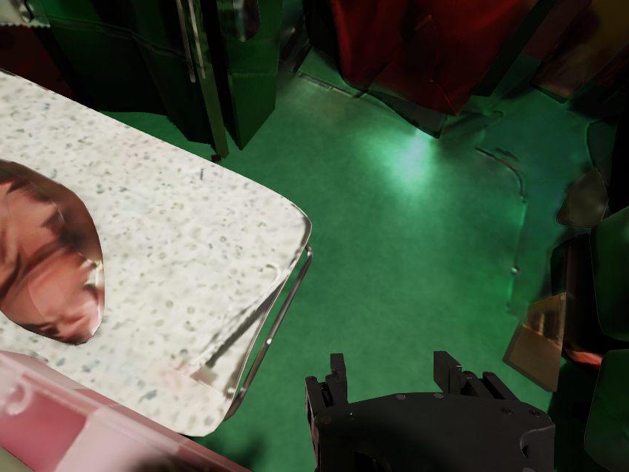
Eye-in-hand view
Which has more distance from the camera: the reddish-brown cloth at column 57, row 240 or the surface at column 537, row 128? The surface at column 537, row 128 is further away.
So how far away from us is the surface at column 571, row 245 in this picture? 126 centimeters or so.
How much distance separates the camera from the surface at column 234, row 209? 44 centimeters, roughly.
In this picture, how far from the camera is the surface at column 498, row 118? About 163 centimeters.
depth of the surface at column 426, row 271 Depth: 120 centimeters.
Which is nearer to us in this shot, the surface at column 228, row 349 or the surface at column 484, row 422? The surface at column 484, row 422 is closer.
